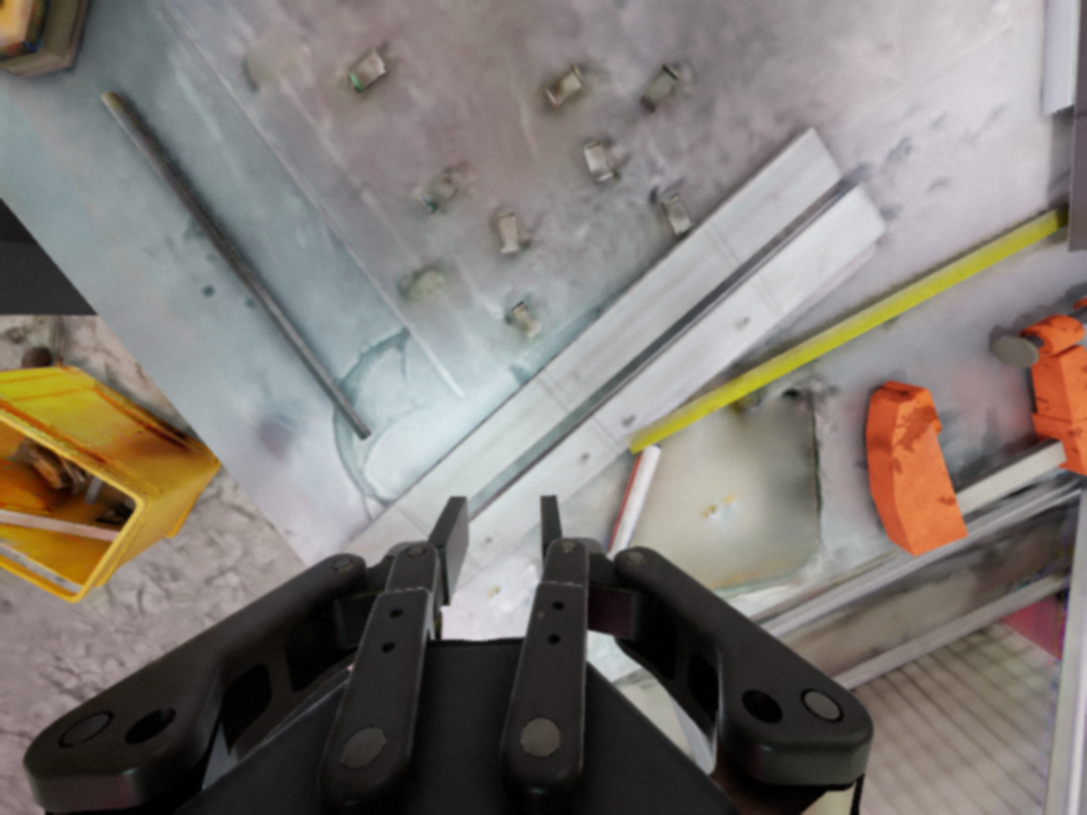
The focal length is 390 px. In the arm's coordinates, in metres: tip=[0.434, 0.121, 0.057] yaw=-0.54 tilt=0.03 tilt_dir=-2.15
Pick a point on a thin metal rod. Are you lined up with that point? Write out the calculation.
Thin metal rod: pixel (300, 351)
Where the gripper would land: (511, 469)
Error right in the picture ~ -0.098 m
Error up in the picture ~ 0.065 m
Picture right, in the arm's axes = (cos(yaw), sin(yaw)) = (cos(-0.54), sin(-0.54)) = (0.858, -0.514)
Picture up, in the arm's axes = (-sin(yaw), cos(yaw)) = (0.514, 0.858)
Move = error right * picture right + error up * picture up = -0.098 * (0.858, -0.514) + 0.065 * (0.514, 0.858) = (-0.051, 0.106) m
New position = tip + move = (0.434, 0.121) + (-0.051, 0.106) = (0.383, 0.227) m
Distance to move = sqrt((-0.051)**2 + 0.106**2) = 0.118 m
Lined up (within 0.02 m)? 0.118 >= 0.02, so no
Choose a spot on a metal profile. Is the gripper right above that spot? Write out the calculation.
Metal profile: pixel (548, 394)
Where the gripper would land: (511, 469)
Error right in the picture ~ 0.019 m
Error up in the picture ~ 0.043 m
Picture right, in the arm's axes = (cos(yaw), sin(yaw)) = (cos(-0.54), sin(-0.54)) = (0.858, -0.514)
Picture up, in the arm's axes = (-sin(yaw), cos(yaw)) = (0.514, 0.858)
Move = error right * picture right + error up * picture up = 0.019 * (0.858, -0.514) + 0.043 * (0.514, 0.858) = (0.038, 0.027) m
New position = tip + move = (0.434, 0.121) + (0.038, 0.027) = (0.472, 0.148) m
Distance to move = sqrt(0.038**2 + 0.027**2) = 0.047 m
Lined up (within 0.02 m)? 0.047 >= 0.02, so no
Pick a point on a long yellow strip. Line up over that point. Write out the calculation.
Long yellow strip: pixel (936, 283)
Where the gripper would land: (511, 469)
Error right in the picture ~ 0.204 m
Error up in the picture ~ 0.093 m
Picture right, in the arm's axes = (cos(yaw), sin(yaw)) = (cos(-0.54), sin(-0.54)) = (0.858, -0.514)
Picture up, in the arm's axes = (-sin(yaw), cos(yaw)) = (0.514, 0.858)
Move = error right * picture right + error up * picture up = 0.204 * (0.858, -0.514) + 0.093 * (0.514, 0.858) = (0.223, -0.025) m
New position = tip + move = (0.434, 0.121) + (0.223, -0.025) = (0.657, 0.096) m
Distance to move = sqrt(0.223**2 + (-0.025)**2) = 0.224 m
Lined up before moving (within 0.02 m)? 0.224 >= 0.02, so no
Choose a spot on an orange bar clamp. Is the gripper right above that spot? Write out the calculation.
Orange bar clamp: pixel (1052, 354)
Where the gripper would land: (511, 469)
Error right in the picture ~ 0.259 m
Error up in the picture ~ 0.060 m
Picture right, in the arm's axes = (cos(yaw), sin(yaw)) = (cos(-0.54), sin(-0.54)) = (0.858, -0.514)
Picture up, in the arm's axes = (-sin(yaw), cos(yaw)) = (0.514, 0.858)
Move = error right * picture right + error up * picture up = 0.259 * (0.858, -0.514) + 0.060 * (0.514, 0.858) = (0.253, -0.082) m
New position = tip + move = (0.434, 0.121) + (0.253, -0.082) = (0.687, 0.039) m
Distance to move = sqrt(0.253**2 + (-0.082)**2) = 0.266 m
Lined up (within 0.02 m)? 0.266 >= 0.02, so no
